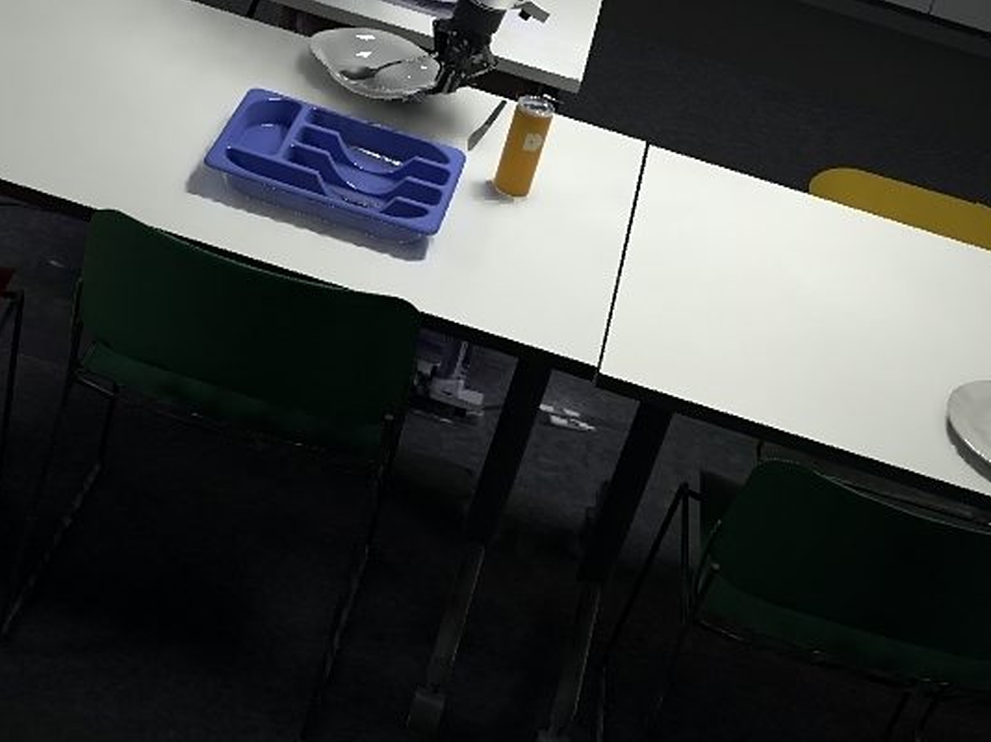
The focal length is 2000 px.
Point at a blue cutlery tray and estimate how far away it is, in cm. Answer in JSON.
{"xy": [308, 154], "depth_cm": 293.1}
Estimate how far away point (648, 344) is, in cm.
278.4
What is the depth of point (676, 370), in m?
2.744
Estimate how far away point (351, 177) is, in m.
2.979
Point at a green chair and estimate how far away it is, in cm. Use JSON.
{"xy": [164, 332], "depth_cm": 277.5}
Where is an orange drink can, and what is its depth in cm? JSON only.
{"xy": [524, 169], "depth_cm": 302.4}
